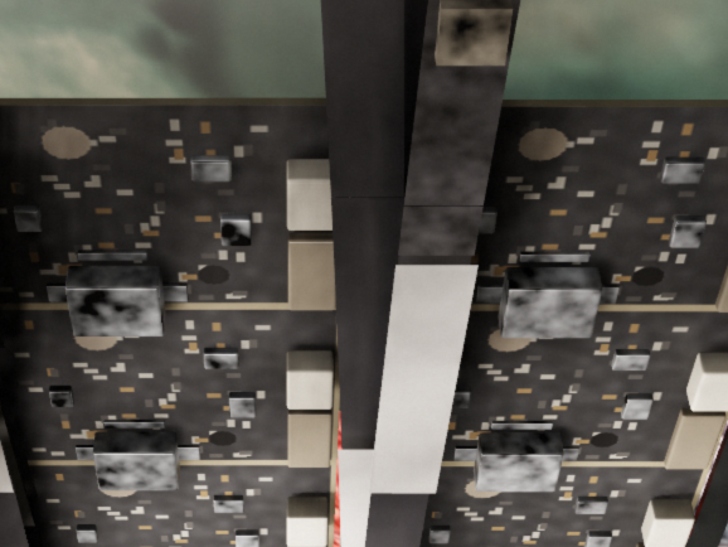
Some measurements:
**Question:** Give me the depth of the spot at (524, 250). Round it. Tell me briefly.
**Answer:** Approximately 0.11 metres.

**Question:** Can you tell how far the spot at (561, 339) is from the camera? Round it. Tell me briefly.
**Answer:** Looks like 0.12 metres.

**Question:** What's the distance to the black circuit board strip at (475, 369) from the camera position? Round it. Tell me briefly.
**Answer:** I'd estimate 0.13 metres.

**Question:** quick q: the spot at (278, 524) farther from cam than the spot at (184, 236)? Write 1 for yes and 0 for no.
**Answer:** 1

